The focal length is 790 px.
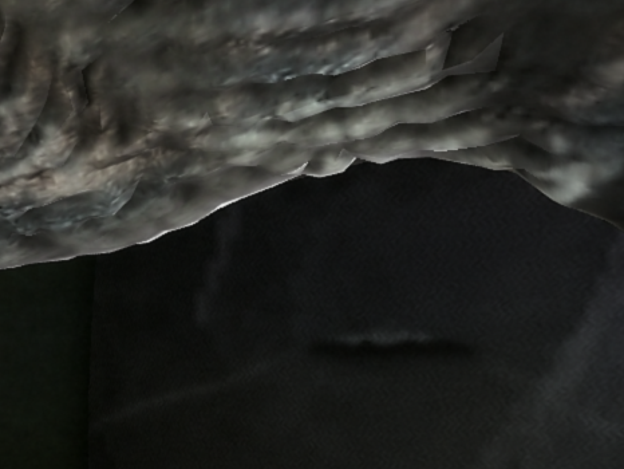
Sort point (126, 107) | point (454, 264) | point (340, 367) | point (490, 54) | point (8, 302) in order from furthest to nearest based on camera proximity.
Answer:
point (8, 302) > point (340, 367) > point (454, 264) > point (126, 107) > point (490, 54)

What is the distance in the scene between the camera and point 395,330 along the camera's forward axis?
1.150 feet

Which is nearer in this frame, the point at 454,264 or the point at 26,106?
the point at 26,106

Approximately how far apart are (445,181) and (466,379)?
0.09 meters

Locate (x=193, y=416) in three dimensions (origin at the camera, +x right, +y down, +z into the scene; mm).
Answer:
(-63, 96, 413)

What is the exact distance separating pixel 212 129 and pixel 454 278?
193mm

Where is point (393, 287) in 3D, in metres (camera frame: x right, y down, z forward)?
(0.035, 0.023, 0.350)

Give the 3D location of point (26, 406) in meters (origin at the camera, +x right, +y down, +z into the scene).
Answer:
(-0.169, 0.102, 0.454)

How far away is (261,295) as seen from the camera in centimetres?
38.6

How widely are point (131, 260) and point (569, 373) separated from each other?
24.4 cm

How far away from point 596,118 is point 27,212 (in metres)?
0.13

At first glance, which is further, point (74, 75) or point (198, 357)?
point (198, 357)

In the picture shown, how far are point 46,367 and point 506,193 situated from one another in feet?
0.95

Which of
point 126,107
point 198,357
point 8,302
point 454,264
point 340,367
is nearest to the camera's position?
point 126,107

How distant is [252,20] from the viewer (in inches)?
5.47

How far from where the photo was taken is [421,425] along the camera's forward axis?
0.35 m

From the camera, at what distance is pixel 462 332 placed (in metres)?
0.34

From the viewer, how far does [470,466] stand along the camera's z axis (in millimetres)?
342

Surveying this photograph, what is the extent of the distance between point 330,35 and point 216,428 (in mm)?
300

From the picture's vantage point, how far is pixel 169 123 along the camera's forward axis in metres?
0.16

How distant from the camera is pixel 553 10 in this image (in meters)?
0.13

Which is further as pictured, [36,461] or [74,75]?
[36,461]

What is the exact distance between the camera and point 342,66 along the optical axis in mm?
147
